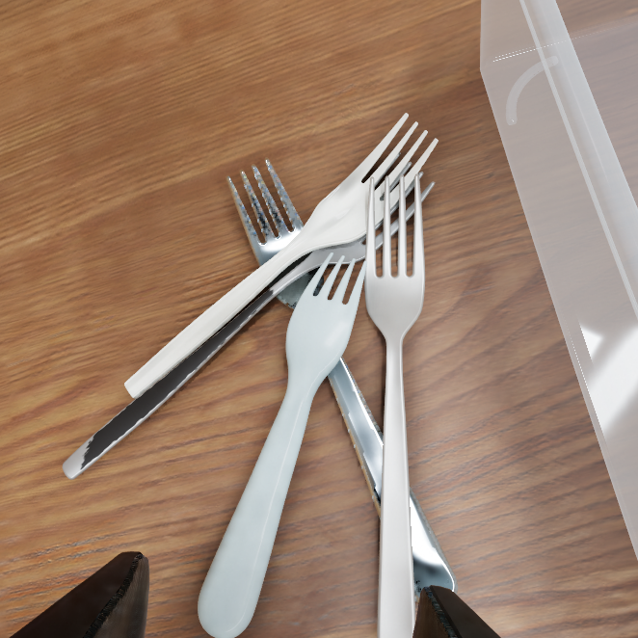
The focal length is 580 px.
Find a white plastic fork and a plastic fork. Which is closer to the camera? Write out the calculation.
White plastic fork: at (347, 207), depth ≈ 25.7 cm
Plastic fork: at (253, 517), depth ≈ 22.3 cm
Comparison: 22.3 < 25.7
Answer: plastic fork
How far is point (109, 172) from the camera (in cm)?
30.0
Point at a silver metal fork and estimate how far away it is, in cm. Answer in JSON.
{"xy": [354, 417], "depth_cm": 22.8}
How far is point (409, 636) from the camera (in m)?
0.20
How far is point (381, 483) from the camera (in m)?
0.22
